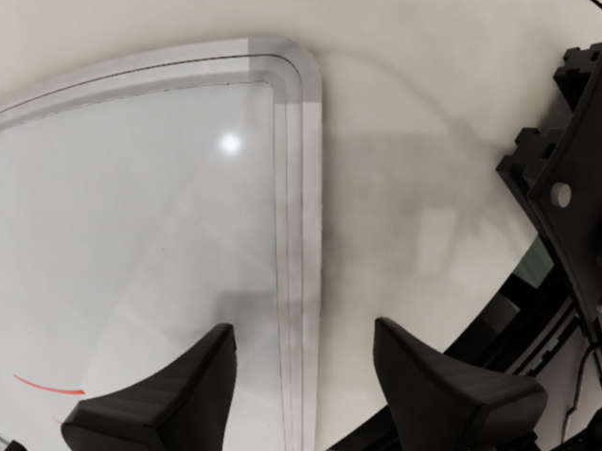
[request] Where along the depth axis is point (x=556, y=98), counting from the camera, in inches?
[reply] 4.4 inches.
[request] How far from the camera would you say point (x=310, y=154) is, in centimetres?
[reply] 10.2 centimetres.
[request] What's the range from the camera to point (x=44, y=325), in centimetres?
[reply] 12.1 centimetres.
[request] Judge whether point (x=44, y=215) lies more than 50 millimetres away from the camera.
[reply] Yes.
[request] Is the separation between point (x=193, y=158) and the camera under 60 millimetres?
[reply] No.
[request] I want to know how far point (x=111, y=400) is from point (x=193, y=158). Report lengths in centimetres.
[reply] 8.6 centimetres.
